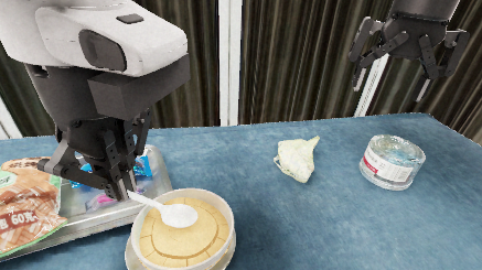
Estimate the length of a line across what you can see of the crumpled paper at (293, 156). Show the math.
Actual span ≈ 6.9 cm
Endpoints: (278, 154), (313, 160)
Span in pixels = √((313 − 278)² + (160 − 154)²) = 36 px
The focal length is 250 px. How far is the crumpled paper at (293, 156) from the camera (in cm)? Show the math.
Distance from the camera = focal length × actual span / span in pixels = 250 × 6.9 / 36 = 47.9 cm
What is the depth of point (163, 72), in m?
0.199
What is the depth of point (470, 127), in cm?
74.2
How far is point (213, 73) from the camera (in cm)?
64.1
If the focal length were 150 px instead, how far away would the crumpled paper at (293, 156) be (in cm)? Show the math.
Distance from the camera = focal length × actual span / span in pixels = 150 × 6.9 / 36 = 28.8 cm
